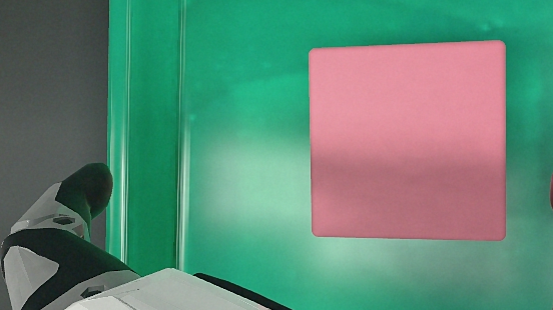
Question: the camera and the spot at <188, 291> less than 0.06 m apart?
(1) No (2) Yes
Answer: (1) No

Question: The spot at <550, 301> and the pink block located at <368, 110>: which one is nearer to the camera?
(1) the spot at <550, 301> (2) the pink block located at <368, 110>
Answer: (2) the pink block located at <368, 110>

Question: Would you say the spot at <401, 34> lies more than 0.15 m from where the camera is?
(1) Yes (2) No
Answer: (1) Yes

Question: Depth comparison between the spot at <4, 31> and the spot at <156, 283>: which is farther?
(1) the spot at <156, 283> (2) the spot at <4, 31>
Answer: (2) the spot at <4, 31>

Question: Calculate the distance from the pink block located at <368, 110> to the spot at <401, 34>.
(1) 0.07 m (2) 0.04 m (3) 0.03 m (4) 0.02 m
Answer: (1) 0.07 m

Question: The spot at <149, 128> or the spot at <410, 174>, which one's closer?
(1) the spot at <149, 128> (2) the spot at <410, 174>
Answer: (2) the spot at <410, 174>

Question: Give the 3D distance separating the spot at <4, 31> and the spot at <550, 301>.
(1) 0.50 m (2) 0.26 m
Answer: (2) 0.26 m

Question: how far is it the spot at <156, 283> to the spot at <149, 128>
(1) 0.40 m (2) 0.28 m (3) 0.19 m
Answer: (3) 0.19 m

